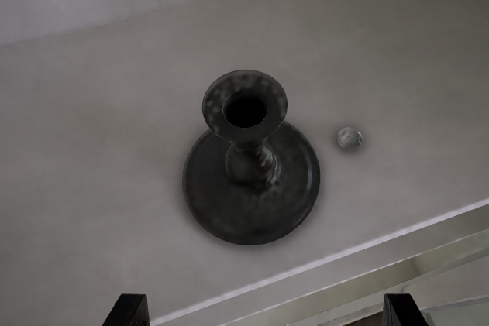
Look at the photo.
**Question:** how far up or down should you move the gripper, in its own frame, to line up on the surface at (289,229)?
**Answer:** Go 3.3cm down.

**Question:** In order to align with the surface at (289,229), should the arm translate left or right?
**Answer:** For the surface at (289,229), it's right.

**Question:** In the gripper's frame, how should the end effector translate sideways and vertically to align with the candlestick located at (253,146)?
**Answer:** It's 0.7cm to the left and 2.9cm up.

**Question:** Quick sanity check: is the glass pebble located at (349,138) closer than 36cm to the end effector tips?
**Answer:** Yes.

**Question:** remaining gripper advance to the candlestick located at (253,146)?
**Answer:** Around 8.7cm to go.

